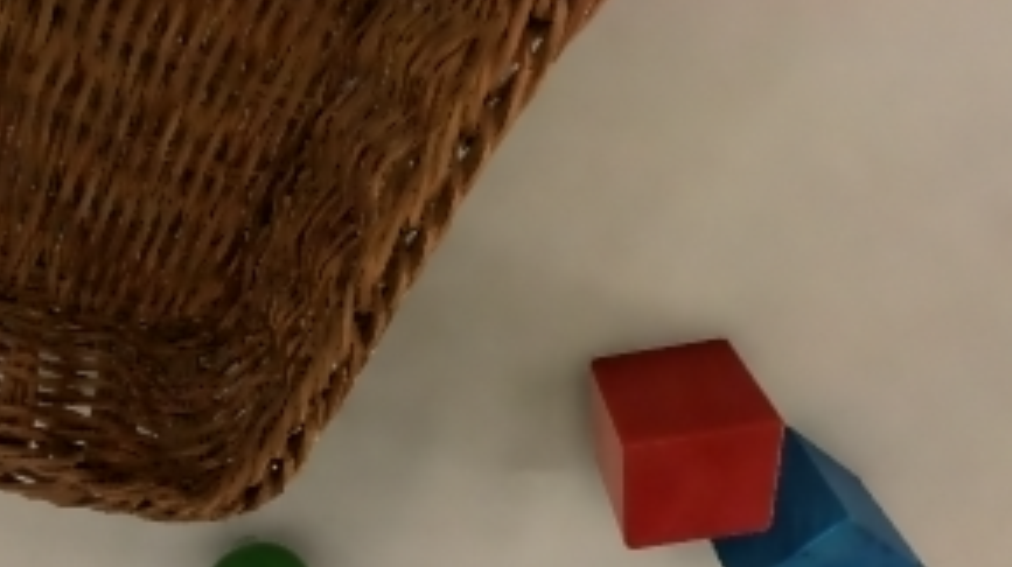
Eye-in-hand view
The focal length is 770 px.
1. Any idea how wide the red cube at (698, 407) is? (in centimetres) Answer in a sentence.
The real width of the red cube at (698, 407) is roughly 6.6 centimetres.
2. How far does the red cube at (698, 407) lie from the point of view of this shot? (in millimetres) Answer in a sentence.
The estimated depth of the red cube at (698, 407) from the camera is 244 millimetres.
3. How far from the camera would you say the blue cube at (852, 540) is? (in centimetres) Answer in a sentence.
From the viewpoint of this photo, the blue cube at (852, 540) is 26.6 centimetres away.
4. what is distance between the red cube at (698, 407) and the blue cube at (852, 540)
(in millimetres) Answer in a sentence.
A straight line from the red cube at (698, 407) to the blue cube at (852, 540) would be 80 millimetres long.
